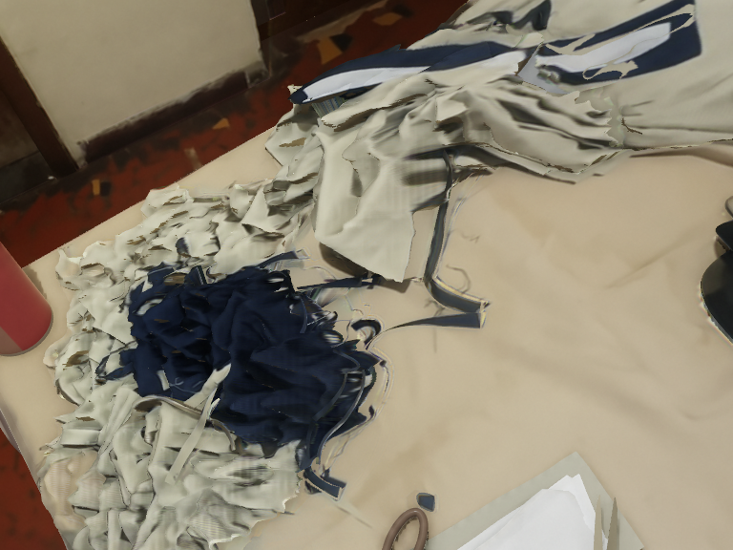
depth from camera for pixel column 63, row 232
200.7 cm
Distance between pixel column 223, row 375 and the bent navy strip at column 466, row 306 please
27.5 cm
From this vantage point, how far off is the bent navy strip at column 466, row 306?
90.3 cm
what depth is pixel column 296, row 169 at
95.1 cm
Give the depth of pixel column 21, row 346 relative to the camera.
90.3 cm
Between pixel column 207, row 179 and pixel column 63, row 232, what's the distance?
111.3 cm
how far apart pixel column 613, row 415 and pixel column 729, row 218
28.8 cm
